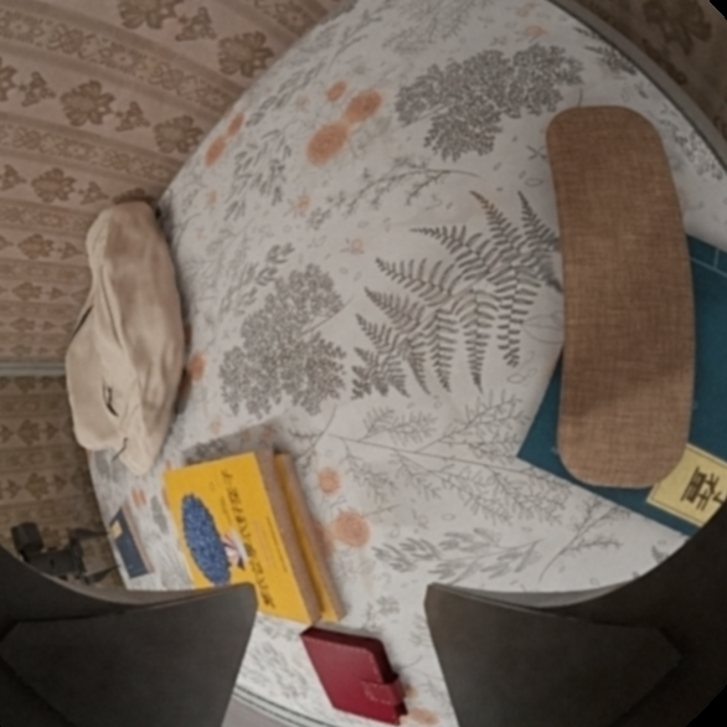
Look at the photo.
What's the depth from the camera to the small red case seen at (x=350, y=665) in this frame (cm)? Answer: around 20.9 centimetres
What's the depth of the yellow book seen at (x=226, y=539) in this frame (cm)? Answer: around 26.2 centimetres
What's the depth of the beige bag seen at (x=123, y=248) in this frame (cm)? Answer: around 33.1 centimetres
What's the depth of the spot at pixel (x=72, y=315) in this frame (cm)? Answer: around 58.4 centimetres
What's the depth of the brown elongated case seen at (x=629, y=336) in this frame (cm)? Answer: around 10.9 centimetres
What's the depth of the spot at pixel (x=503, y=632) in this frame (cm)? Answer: around 4.6 centimetres
